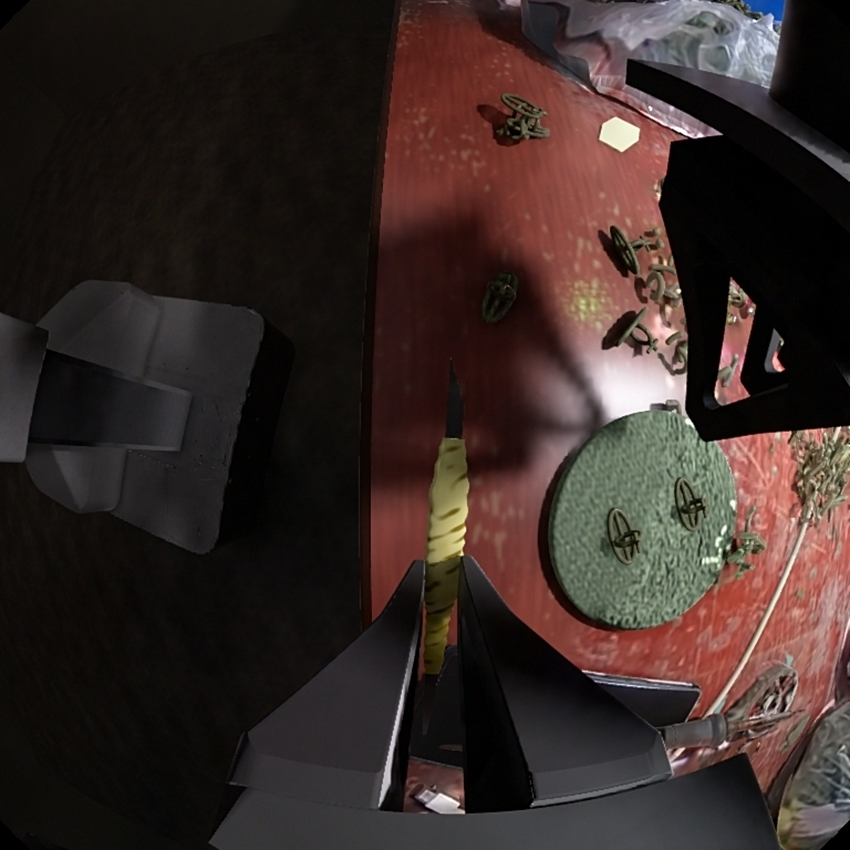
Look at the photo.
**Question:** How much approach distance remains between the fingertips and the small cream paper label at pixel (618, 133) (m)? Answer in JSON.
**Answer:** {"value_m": 0.177}

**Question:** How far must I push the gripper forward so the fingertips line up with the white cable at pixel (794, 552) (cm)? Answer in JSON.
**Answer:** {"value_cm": 4.6}

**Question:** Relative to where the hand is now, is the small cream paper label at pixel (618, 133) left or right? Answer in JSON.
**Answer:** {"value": "right"}

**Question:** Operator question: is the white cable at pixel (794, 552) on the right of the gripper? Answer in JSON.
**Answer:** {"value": true}

